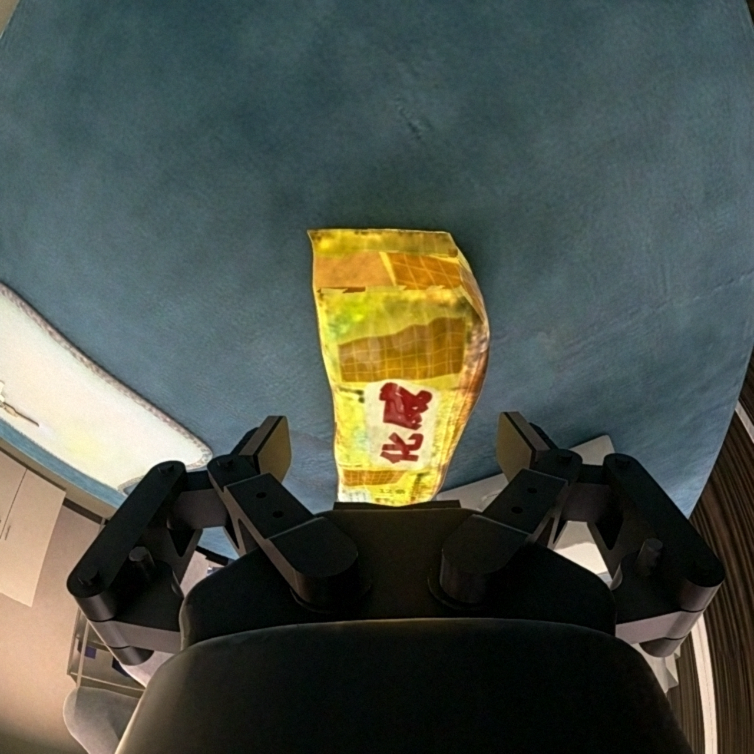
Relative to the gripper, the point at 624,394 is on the right.
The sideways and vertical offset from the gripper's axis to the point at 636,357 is 5.6 inches right and 1.0 inches up.
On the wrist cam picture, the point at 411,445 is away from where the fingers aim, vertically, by 0.6 inches down.
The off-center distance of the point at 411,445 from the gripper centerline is 0.3 inches right.
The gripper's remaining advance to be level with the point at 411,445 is 0.6 inches.
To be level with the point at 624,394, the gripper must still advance 2.3 inches.
